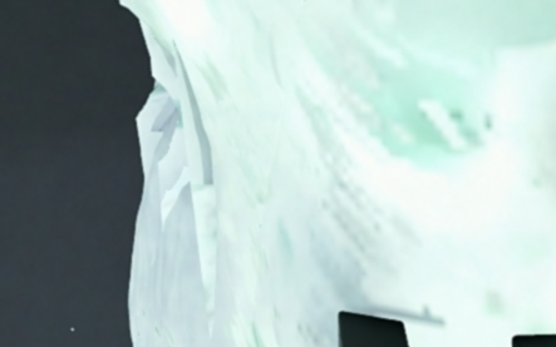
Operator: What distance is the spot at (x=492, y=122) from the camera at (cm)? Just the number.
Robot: 13.3
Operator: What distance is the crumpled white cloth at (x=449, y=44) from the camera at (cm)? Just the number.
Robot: 13.0
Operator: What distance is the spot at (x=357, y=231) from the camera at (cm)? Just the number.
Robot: 14.4
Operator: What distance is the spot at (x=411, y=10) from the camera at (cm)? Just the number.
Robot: 12.9
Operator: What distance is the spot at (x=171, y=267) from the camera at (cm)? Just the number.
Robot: 21.4
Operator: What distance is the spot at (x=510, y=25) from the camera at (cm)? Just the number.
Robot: 12.6
